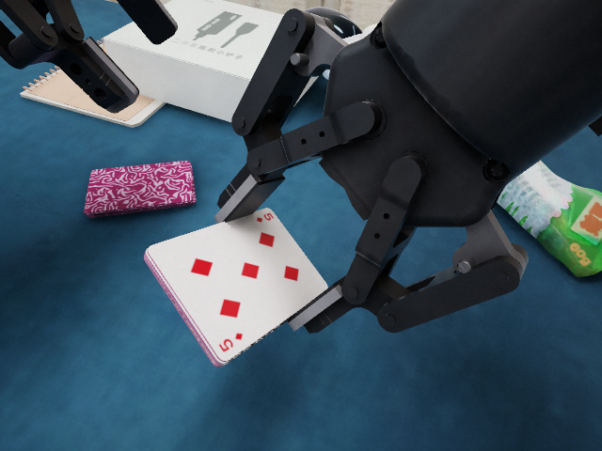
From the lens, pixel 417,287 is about 20 centimeters away.
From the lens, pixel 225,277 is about 20 centimeters away.
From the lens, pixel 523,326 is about 31 centimeters away.
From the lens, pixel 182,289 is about 18 centimeters away.
